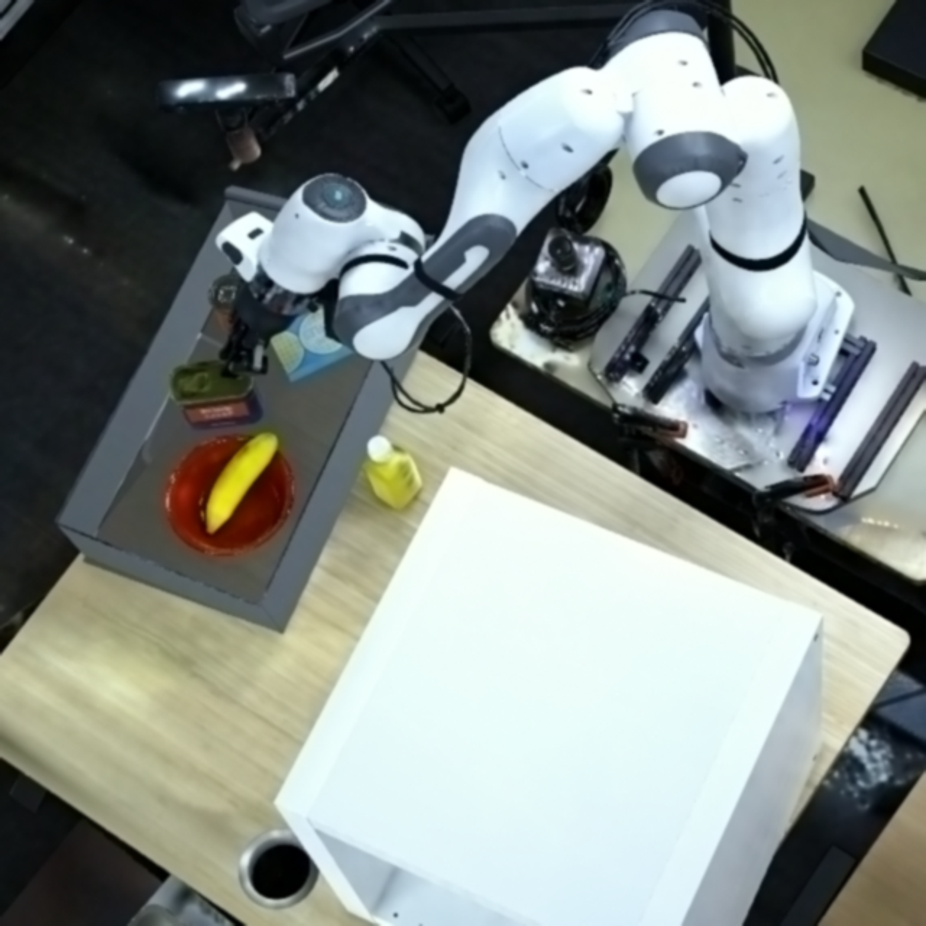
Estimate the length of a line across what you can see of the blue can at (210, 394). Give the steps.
True size ≈ 10.6 cm
Edge pixels: (172, 399), (258, 389)
Size in pixels = sqrt((258 - 172)^2 + (399 - 389)^2) = 87 px
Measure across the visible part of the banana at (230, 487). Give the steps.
True size ≈ 13.6 cm
Edge pixels: (207, 520), (270, 432)
Size in pixels = sqrt((270 - 207)^2 + (520 - 432)^2) = 108 px
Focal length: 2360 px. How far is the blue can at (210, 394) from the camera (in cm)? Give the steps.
Distance = focal length * true size / size in pixels = 2360 * 10.6 / 87 = 287.5 cm
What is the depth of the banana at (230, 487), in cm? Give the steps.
Distance = focal length * true size / size in pixels = 2360 * 13.6 / 108 = 297.2 cm
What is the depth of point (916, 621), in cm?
379.4
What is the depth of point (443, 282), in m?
2.572
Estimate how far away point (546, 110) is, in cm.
246.0
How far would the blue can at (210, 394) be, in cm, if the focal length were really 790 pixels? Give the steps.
Distance = focal length * true size / size in pixels = 790 * 10.6 / 87 = 96.3 cm
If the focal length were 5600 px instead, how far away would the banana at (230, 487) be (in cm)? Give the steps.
Distance = focal length * true size / size in pixels = 5600 * 13.6 / 108 = 705.2 cm
